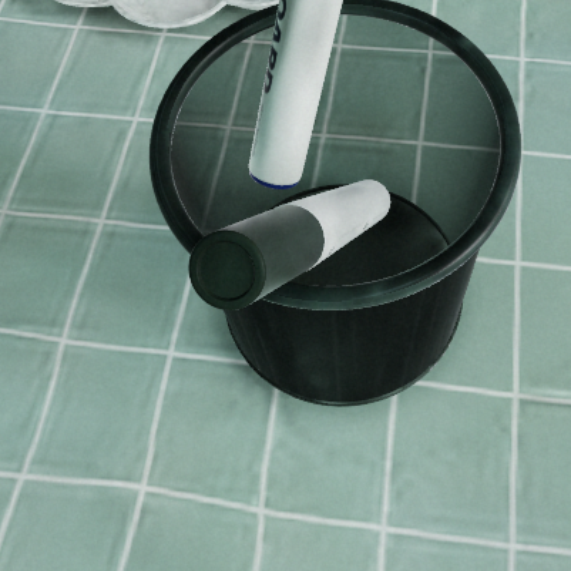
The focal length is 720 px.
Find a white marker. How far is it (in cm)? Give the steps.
Pixel: (299, 14)
Edge pixels: (273, 29), (333, 43)
Size in pixels = sqrt((333 - 273)**2 + (43 - 29)**2) = 62 px
Physical size ~ 1.5 cm
Depth = focal length * physical size / size in pixels = 720 * 1.5 / 62 = 17.4 cm
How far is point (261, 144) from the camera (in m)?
0.19
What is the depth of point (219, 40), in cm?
18.6
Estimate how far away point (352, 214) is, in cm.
19.3
